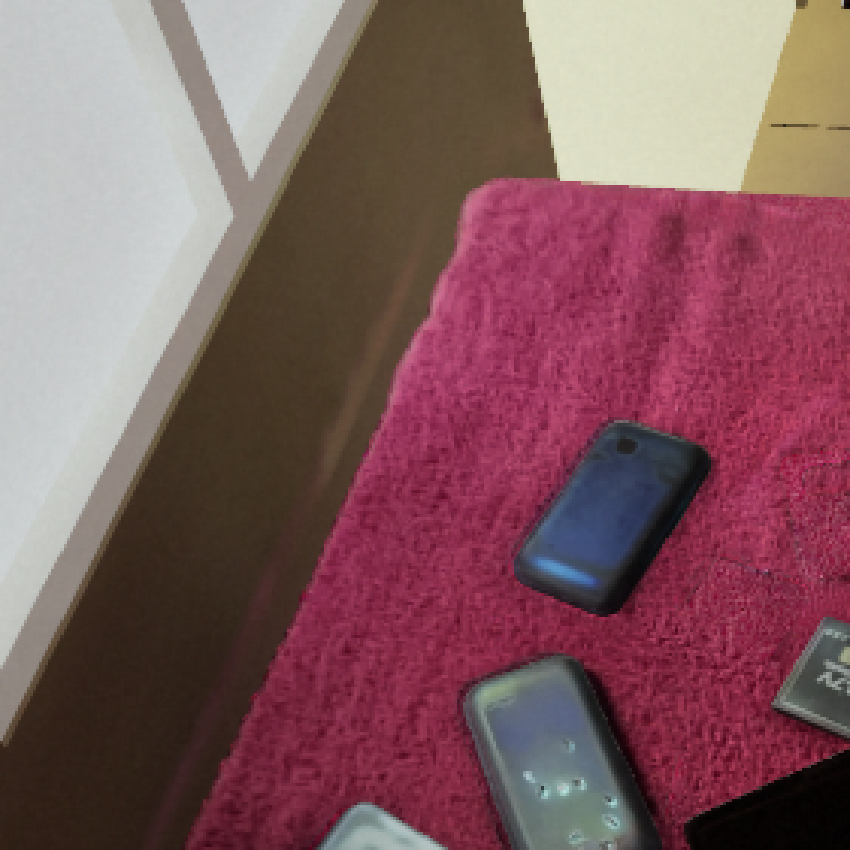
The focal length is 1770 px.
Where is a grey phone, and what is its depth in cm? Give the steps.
Location: (527, 706)
Opposite edges: (496, 806), (622, 758)
Apparent size = sqrt((622 - 496)**2 + (806 - 758)**2) = 135 px
Physical size ~ 6.1 cm
Distance from the camera = focal length * physical size / apparent size = 1770 * 6.1 / 135 = 80.0 cm
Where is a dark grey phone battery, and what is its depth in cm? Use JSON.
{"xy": [845, 676], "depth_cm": 79.0}
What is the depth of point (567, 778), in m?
0.793
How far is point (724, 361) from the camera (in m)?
0.933
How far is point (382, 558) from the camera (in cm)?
91.5
